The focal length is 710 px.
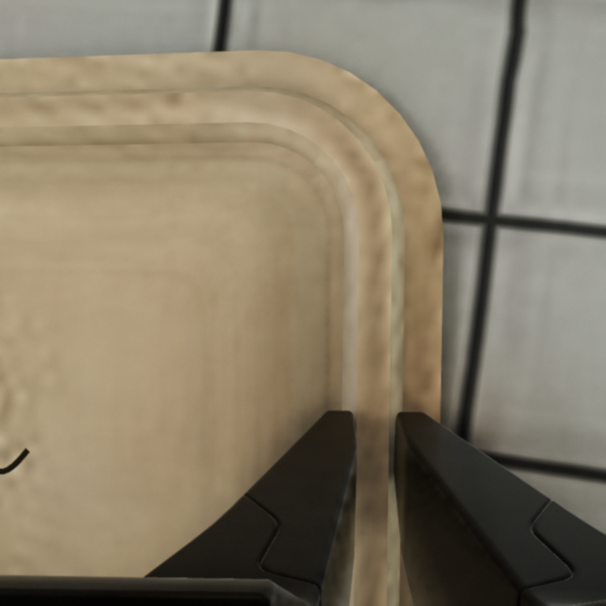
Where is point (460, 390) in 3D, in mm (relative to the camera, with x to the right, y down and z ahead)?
(25, 14, 114)

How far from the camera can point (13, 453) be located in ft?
0.376

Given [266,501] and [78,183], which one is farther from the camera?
[78,183]

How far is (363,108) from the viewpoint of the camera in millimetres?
113

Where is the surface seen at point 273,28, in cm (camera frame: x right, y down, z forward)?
(-0.5, -4.5, 11.8)

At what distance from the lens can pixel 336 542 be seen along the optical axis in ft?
0.231

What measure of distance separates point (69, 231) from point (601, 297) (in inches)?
3.32

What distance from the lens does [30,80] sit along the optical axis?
4.77 inches

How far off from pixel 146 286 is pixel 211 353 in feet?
0.049

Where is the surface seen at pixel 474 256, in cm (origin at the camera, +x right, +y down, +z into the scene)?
(2.8, -0.7, 11.4)

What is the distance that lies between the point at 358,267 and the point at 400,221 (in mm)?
10

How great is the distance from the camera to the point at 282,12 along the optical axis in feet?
0.385

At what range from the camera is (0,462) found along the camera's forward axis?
0.115 metres

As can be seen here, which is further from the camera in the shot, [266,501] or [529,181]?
[529,181]

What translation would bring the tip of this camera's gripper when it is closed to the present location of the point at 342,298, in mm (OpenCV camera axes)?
(-4, -23, 2)

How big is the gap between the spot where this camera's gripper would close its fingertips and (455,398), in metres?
0.016

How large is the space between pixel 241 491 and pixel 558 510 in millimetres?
51

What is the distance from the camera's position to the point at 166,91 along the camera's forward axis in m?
0.114

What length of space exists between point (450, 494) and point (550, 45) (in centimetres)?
7.4

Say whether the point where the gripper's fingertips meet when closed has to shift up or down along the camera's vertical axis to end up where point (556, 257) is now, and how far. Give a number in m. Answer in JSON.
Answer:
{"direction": "up", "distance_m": 0.029}

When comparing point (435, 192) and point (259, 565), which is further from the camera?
point (435, 192)

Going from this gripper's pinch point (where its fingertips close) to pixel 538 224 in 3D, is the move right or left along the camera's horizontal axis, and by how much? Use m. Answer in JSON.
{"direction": "right", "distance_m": 0.027}

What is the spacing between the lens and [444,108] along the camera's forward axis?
0.375 ft

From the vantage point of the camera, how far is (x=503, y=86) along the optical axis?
0.113 meters

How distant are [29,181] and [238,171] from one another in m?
0.034
